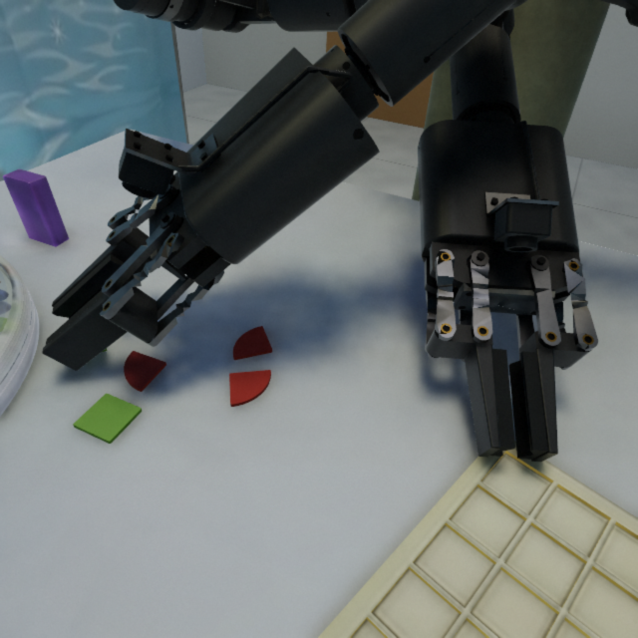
- real distance the purple block at (42, 227) to the spot at pixel (142, 194): 20 cm
- measured distance the spot at pixel (10, 277) to the spot at pixel (35, 179): 10 cm
- the purple block at (42, 227) depth: 41 cm
- nearest to cam (the spot at pixel (142, 194)|the spot at pixel (35, 179)): The spot at pixel (142, 194)
- lens-to-spot at pixel (357, 103) distance: 25 cm
- depth at the spot at pixel (285, 69): 27 cm
